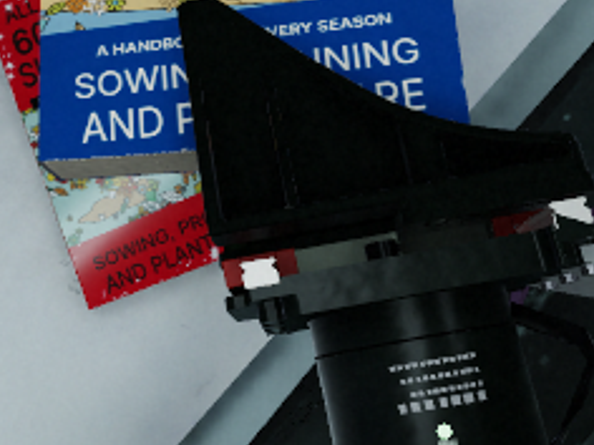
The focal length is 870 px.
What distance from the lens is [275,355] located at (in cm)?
61.4

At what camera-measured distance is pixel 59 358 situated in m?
0.526

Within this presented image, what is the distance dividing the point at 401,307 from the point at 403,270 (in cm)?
1.2

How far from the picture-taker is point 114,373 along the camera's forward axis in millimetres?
529

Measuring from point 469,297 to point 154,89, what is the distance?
109mm

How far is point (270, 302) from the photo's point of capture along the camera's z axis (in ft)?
0.777

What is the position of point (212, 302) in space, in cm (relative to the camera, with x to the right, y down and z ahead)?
(-5.2, 4.8, 53.6)

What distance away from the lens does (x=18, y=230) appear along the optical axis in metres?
0.528

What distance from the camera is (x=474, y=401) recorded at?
0.235 metres

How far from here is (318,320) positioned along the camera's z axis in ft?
0.834

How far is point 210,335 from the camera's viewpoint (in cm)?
53.4

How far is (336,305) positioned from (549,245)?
0.181 feet

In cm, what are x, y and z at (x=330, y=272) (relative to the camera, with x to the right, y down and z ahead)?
(0.8, 1.3, 23.1)

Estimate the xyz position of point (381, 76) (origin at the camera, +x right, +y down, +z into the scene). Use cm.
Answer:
(2.5, -4.4, 26.3)

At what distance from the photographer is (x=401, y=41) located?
26.5 cm
